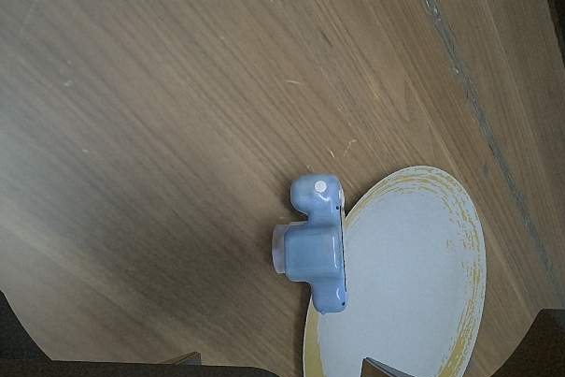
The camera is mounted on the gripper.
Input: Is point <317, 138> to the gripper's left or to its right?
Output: Right
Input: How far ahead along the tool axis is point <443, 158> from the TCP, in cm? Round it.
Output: 25 centimetres
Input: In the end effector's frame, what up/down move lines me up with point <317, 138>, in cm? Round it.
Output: Up: 5 centimetres
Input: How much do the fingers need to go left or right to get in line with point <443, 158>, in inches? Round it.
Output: Right: 6 inches
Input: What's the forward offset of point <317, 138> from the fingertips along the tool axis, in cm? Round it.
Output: 16 centimetres
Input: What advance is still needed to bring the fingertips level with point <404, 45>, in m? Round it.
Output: 0.24 metres
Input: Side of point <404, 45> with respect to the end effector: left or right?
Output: Right
